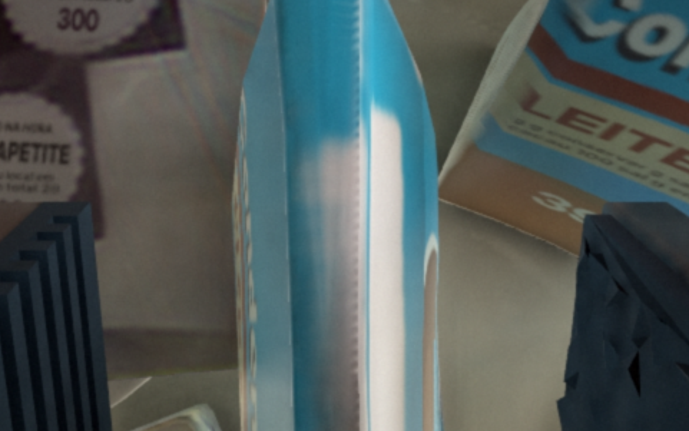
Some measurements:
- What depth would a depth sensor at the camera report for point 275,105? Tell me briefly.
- Estimated at 9.5cm.
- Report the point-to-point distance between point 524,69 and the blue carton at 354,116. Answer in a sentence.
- I'd say 7.8cm.
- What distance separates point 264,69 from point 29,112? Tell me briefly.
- Around 9.8cm, point to point.
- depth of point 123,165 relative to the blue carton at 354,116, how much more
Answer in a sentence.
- It's 10.0cm deeper.
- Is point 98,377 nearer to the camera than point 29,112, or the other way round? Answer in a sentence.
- Point 98,377 is the nearer one.
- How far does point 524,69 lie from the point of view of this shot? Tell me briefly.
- Estimated at 14.6cm.
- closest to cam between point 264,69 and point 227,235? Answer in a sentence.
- Point 264,69 is nearer the lens.
